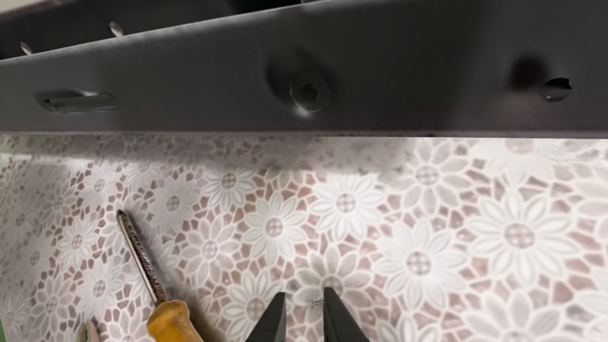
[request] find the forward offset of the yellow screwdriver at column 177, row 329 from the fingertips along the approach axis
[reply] approx. 0.5 in
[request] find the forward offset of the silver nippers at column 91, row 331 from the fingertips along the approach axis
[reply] approx. 1.3 in
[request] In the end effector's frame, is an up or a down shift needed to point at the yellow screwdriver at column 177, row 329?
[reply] down
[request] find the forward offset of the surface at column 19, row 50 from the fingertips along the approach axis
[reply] approx. 0.9 in
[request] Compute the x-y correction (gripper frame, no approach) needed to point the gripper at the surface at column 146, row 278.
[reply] 3.2 in left / 0.8 in down
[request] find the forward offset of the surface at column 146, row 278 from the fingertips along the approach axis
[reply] approx. 1.4 in
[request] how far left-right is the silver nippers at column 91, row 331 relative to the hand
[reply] 4.5 in left
